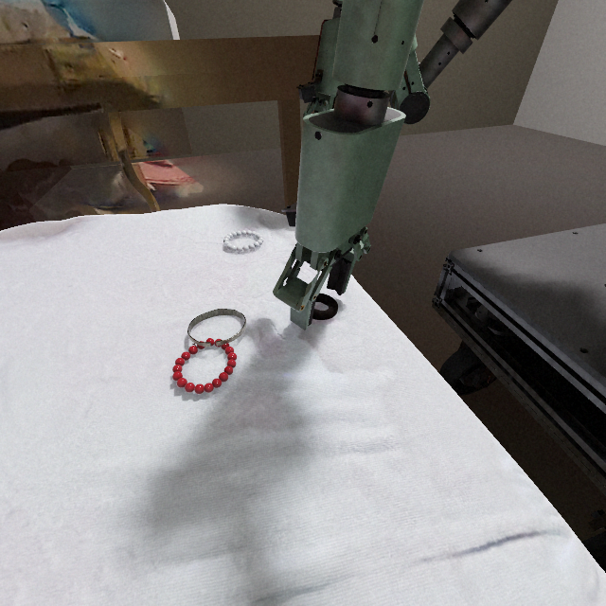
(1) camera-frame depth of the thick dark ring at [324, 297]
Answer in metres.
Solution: 0.370
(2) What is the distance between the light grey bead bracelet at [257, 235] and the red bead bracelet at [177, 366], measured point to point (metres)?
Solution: 0.288
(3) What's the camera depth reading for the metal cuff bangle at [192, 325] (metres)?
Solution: 0.336
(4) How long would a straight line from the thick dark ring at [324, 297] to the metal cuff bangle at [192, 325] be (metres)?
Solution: 0.156
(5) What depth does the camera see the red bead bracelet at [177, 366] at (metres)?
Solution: 0.287
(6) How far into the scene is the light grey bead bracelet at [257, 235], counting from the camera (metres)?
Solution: 0.512
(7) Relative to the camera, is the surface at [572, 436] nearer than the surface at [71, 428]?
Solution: nope
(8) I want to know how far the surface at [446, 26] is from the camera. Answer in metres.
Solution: 0.566
